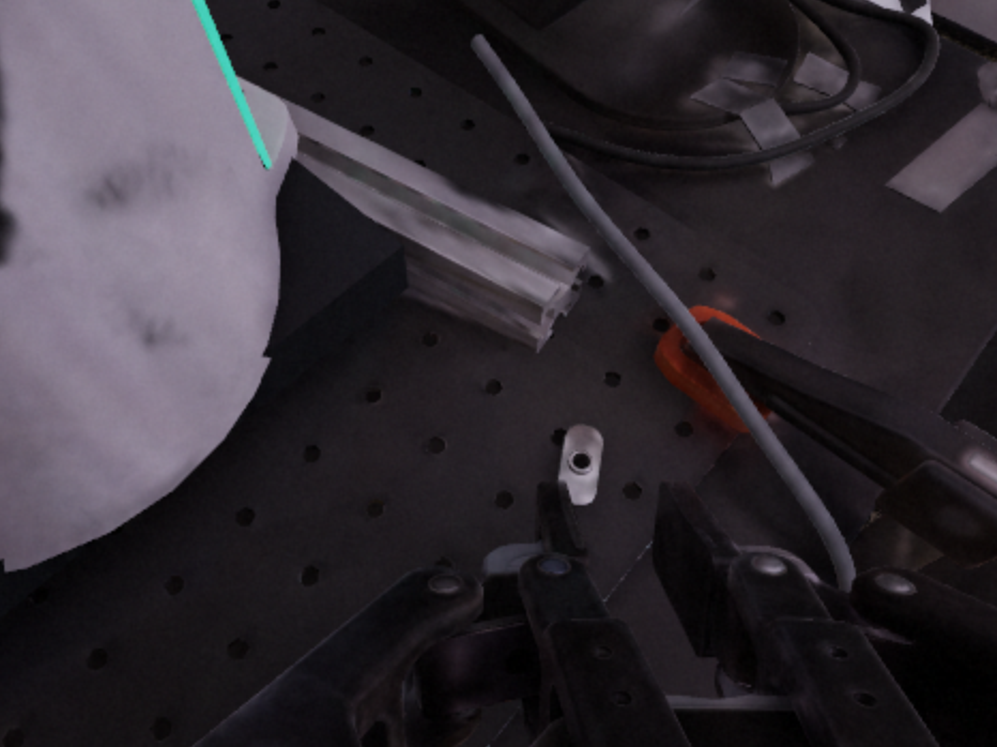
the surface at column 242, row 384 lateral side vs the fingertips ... left
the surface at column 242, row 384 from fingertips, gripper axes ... left by 8.7 cm / up by 2.7 cm / forward by 1.7 cm
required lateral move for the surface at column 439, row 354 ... left
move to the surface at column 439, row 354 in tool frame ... left by 4.1 cm / up by 2.2 cm / forward by 6.8 cm
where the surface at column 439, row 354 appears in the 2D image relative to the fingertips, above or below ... above
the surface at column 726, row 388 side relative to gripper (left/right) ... right
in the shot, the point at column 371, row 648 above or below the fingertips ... below
